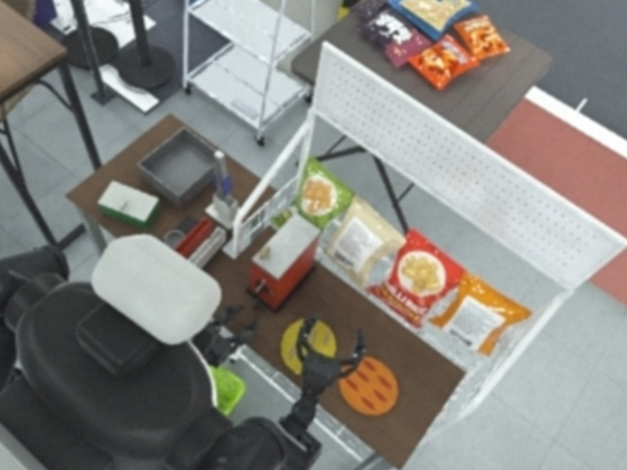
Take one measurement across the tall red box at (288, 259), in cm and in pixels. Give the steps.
Physical span ~ 21.6 cm
Edge pixels: (256, 296), (316, 227)
Span in pixels = sqrt((316 - 256)**2 + (296 - 227)**2) = 91 px
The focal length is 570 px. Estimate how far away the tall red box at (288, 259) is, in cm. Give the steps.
Depth = focal length * physical span / span in pixels = 570 * 21.6 / 91 = 135.3 cm
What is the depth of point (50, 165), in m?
2.66
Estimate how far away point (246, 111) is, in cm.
275.6
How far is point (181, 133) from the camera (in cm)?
161.9
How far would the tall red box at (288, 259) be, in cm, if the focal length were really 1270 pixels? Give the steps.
Depth = focal length * physical span / span in pixels = 1270 * 21.6 / 91 = 301.5 cm
